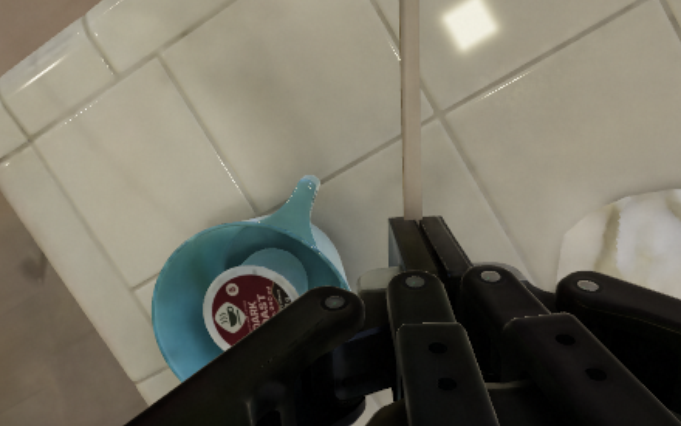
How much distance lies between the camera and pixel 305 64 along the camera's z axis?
0.29 metres

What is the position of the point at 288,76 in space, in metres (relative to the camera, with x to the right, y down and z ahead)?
(-0.027, -0.071, 0.292)

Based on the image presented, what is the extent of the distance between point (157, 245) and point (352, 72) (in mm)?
151

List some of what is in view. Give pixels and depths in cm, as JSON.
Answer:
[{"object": "stirrer", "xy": [406, 20], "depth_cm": 14.8}]

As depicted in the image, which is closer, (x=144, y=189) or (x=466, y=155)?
(x=466, y=155)

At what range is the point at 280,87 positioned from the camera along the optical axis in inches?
11.56

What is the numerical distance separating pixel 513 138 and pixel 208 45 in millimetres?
164

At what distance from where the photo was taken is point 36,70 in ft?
1.01

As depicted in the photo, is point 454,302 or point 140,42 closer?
point 454,302

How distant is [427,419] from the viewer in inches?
3.12

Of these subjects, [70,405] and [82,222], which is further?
[70,405]

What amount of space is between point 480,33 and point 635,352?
0.19 m

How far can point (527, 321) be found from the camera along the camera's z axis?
0.10m

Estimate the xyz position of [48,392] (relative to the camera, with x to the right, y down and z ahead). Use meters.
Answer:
(-0.786, 0.481, 1.539)

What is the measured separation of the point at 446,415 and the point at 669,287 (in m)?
0.25

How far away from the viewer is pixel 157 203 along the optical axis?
0.32 metres

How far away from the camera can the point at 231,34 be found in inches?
11.39

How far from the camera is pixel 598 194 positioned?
28.8cm
